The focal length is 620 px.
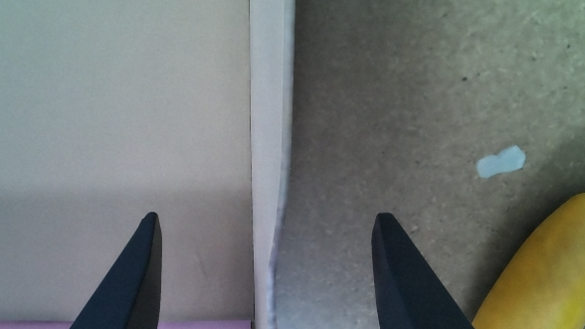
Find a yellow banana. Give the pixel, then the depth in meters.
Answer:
(569, 242), 0.215 meters

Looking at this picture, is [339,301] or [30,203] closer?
[30,203]

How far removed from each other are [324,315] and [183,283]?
6.0cm

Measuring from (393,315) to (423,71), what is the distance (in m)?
0.118

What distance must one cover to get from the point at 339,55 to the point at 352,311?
109 millimetres

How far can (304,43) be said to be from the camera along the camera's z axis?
20.4cm

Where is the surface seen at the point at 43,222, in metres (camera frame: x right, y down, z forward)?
(-0.093, 0.022, 0.225)

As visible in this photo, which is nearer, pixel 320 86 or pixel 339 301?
pixel 320 86

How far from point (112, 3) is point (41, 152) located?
0.198ft

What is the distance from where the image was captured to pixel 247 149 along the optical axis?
21.7 cm

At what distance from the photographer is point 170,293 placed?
0.798ft

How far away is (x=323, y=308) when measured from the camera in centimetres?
25.4

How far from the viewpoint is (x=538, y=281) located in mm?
220

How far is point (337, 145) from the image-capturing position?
0.221 metres

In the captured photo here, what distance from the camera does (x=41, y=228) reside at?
8.92 inches

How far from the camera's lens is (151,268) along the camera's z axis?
0.368 ft

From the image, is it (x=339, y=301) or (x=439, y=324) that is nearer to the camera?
(x=439, y=324)

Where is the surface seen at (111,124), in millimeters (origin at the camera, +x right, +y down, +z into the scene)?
(-62, -14, 210)
